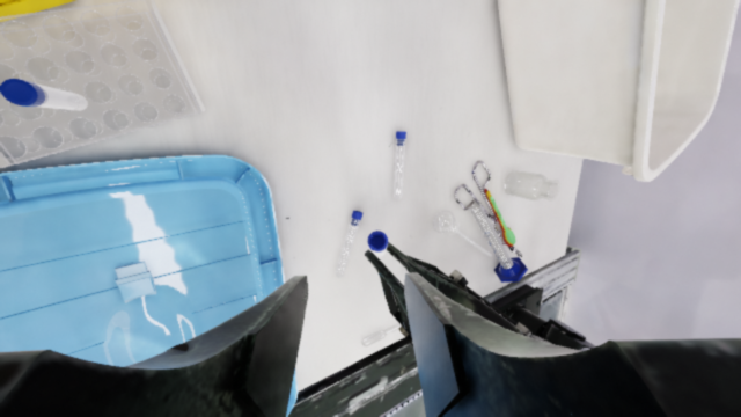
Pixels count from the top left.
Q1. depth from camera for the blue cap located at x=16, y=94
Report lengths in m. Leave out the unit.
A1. 0.141

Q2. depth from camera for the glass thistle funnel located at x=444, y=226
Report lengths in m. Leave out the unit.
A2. 0.449

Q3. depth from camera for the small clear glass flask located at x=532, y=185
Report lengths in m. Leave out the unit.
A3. 0.462

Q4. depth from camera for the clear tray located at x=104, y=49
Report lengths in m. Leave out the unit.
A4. 0.211

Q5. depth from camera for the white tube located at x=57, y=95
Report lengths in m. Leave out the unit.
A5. 0.167

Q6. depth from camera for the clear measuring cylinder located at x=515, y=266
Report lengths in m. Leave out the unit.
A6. 0.524

